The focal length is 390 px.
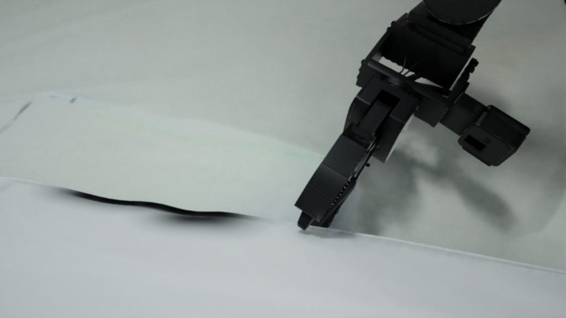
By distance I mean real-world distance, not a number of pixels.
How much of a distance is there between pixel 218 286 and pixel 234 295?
0.036 ft

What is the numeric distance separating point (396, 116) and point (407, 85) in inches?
2.06

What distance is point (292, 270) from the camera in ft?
0.82

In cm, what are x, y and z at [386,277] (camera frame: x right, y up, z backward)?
(7.0, -8.0, -26.1)

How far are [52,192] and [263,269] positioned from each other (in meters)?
0.24

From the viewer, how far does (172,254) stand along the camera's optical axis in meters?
0.25

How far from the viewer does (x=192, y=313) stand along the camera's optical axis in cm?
20.6

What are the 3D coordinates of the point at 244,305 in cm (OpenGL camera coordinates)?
(-2.1, -8.0, -21.0)

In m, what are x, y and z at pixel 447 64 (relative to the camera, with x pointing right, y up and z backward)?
(0.175, 0.101, -0.412)

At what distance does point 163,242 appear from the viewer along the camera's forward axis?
0.885ft

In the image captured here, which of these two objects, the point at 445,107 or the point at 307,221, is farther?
the point at 445,107

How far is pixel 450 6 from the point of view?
35.7cm

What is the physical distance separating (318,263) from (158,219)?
0.468 feet

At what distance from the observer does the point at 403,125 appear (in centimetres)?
35.2

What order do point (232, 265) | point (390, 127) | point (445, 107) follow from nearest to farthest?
point (232, 265)
point (390, 127)
point (445, 107)

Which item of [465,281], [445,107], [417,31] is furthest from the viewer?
[417,31]

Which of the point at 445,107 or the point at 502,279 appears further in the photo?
the point at 445,107

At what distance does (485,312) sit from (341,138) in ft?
0.53

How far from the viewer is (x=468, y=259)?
32.2 cm

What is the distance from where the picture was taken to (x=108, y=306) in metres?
0.21

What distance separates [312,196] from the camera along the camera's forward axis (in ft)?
1.03

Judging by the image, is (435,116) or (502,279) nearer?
(502,279)
